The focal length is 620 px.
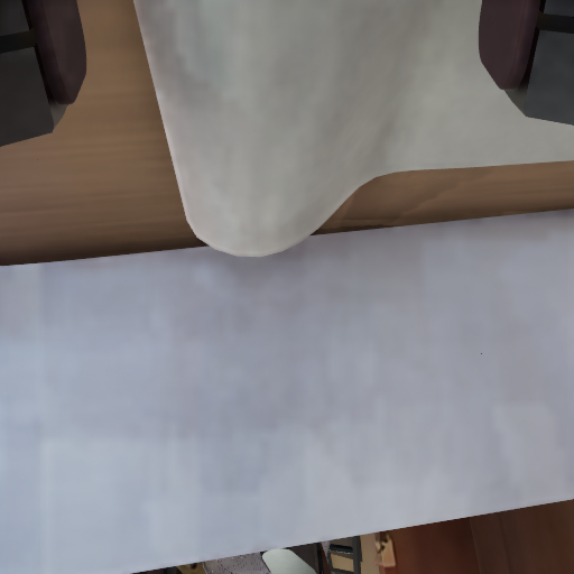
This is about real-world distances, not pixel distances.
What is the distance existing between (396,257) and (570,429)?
0.393ft

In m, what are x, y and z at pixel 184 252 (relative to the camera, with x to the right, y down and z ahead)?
(-0.053, -0.018, 0.317)

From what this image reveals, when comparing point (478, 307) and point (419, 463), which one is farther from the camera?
point (478, 307)

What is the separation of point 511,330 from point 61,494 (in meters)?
0.23

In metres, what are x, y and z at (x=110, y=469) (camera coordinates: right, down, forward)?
(-0.079, 0.082, 0.278)

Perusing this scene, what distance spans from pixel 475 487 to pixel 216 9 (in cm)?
24.0

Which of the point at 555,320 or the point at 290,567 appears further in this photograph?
the point at 290,567

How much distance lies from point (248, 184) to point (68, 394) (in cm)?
14.7

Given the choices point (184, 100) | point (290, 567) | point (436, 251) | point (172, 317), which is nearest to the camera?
point (184, 100)

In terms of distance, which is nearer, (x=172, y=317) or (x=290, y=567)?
(x=172, y=317)

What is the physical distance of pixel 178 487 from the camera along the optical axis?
0.28m

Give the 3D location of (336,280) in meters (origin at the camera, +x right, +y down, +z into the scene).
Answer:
(0.026, -0.003, 0.318)

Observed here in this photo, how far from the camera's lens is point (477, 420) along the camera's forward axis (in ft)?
0.98

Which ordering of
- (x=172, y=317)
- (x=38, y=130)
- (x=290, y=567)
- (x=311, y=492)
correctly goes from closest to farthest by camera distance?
(x=38, y=130) < (x=311, y=492) < (x=172, y=317) < (x=290, y=567)

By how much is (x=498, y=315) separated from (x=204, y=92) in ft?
0.70

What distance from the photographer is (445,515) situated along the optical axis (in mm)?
282

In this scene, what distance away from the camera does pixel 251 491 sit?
0.28 meters

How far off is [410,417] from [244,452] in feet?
0.27

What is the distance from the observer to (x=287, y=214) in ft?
0.77

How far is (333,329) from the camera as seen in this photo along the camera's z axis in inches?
12.17

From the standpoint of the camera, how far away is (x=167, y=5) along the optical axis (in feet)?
0.46

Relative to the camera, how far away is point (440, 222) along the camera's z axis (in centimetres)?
33.5

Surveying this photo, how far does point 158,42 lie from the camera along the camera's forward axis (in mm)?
154
